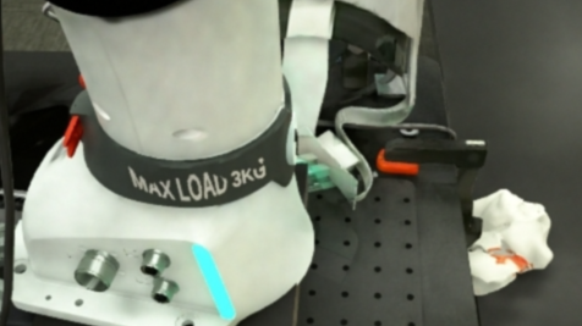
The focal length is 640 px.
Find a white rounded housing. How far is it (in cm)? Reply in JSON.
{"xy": [360, 1], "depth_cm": 48.1}
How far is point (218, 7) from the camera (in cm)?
28.3
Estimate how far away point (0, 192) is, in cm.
48.9
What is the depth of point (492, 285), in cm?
67.7
